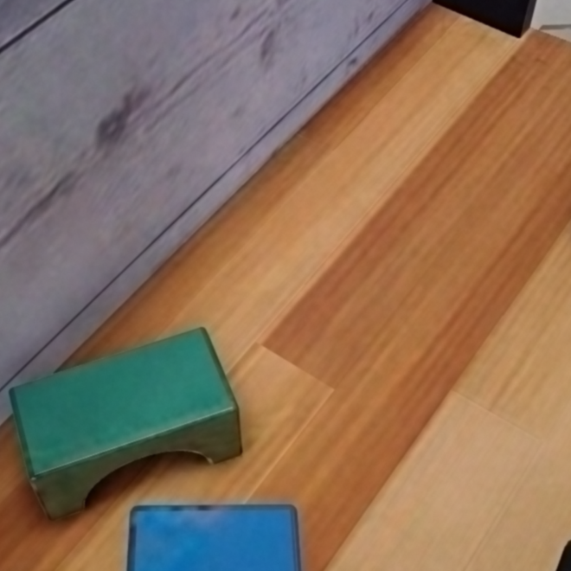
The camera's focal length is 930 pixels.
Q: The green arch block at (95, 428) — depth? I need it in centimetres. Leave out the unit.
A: 25.6
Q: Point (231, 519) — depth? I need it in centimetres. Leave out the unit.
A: 15.9
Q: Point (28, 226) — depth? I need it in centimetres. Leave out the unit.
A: 25.3
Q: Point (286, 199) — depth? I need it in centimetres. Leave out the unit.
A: 34.7
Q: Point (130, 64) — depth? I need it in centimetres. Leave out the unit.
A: 25.7
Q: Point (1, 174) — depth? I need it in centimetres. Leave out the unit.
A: 23.3
